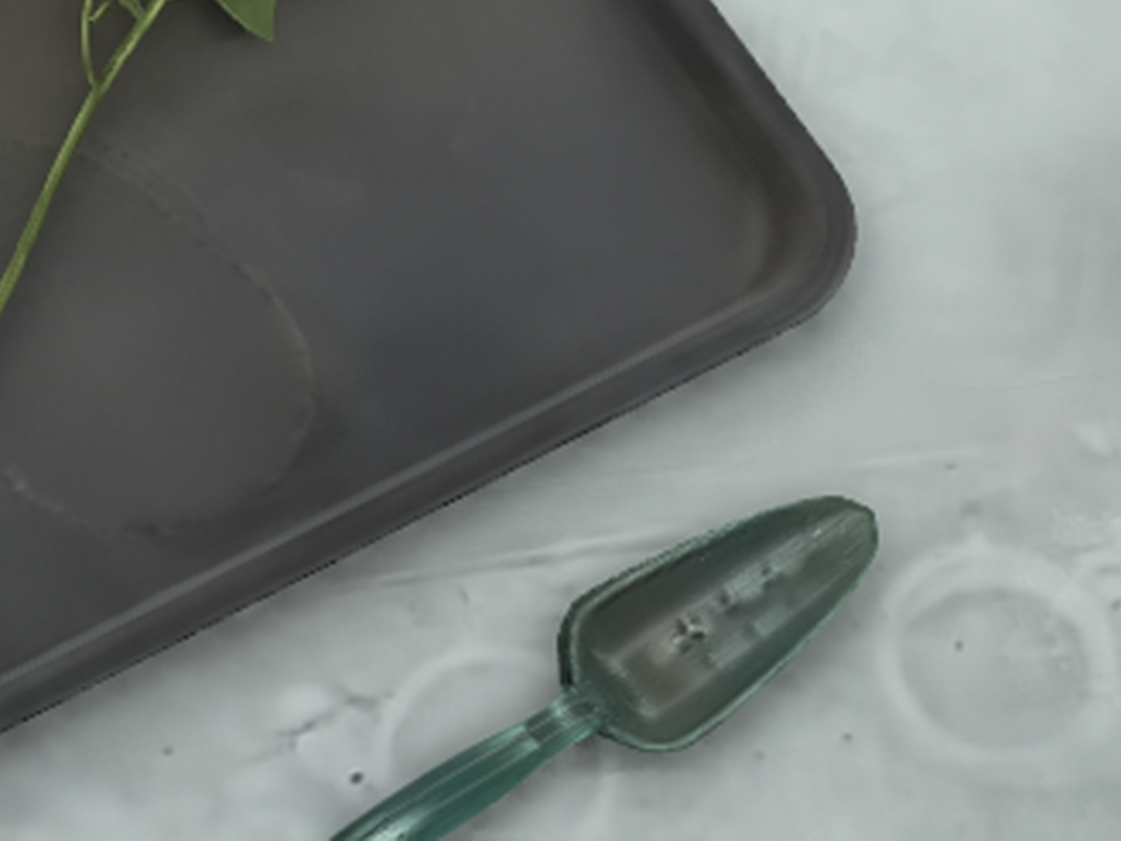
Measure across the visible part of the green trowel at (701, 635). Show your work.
Physical size: about 15.0 cm
Edge pixels: (400, 787), (877, 548)
Size in pixels = sqrt((877 - 400)^2 + (787 - 548)^2) = 534 px
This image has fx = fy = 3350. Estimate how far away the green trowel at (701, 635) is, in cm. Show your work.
Depth = focal length * physical size / size in pixels = 3350 * 15.0 / 534 = 94.1 cm
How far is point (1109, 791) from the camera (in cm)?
92.7
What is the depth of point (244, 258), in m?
0.985
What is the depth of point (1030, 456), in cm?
98.1
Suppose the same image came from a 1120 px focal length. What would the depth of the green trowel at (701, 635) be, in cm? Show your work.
Depth = focal length * physical size / size in pixels = 1120 * 15.0 / 534 = 31.5 cm
